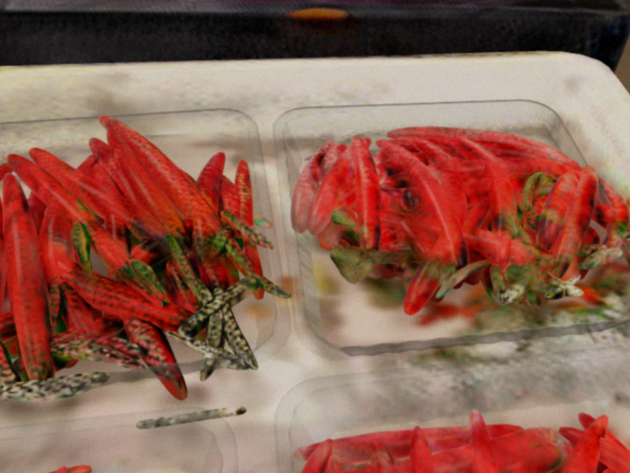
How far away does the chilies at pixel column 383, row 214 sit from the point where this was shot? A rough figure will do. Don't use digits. twenty-three centimetres
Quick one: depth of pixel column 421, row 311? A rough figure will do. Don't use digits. twenty-two centimetres
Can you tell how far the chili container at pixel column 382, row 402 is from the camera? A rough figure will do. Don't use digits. nineteen centimetres
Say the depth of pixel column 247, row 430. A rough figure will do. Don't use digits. nineteen centimetres
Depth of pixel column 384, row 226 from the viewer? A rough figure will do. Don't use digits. twenty-three centimetres
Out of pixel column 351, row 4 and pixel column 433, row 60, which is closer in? pixel column 433, row 60
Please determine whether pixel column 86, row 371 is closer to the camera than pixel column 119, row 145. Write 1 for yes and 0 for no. 1
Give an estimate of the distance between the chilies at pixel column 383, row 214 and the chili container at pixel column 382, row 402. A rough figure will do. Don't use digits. seven centimetres
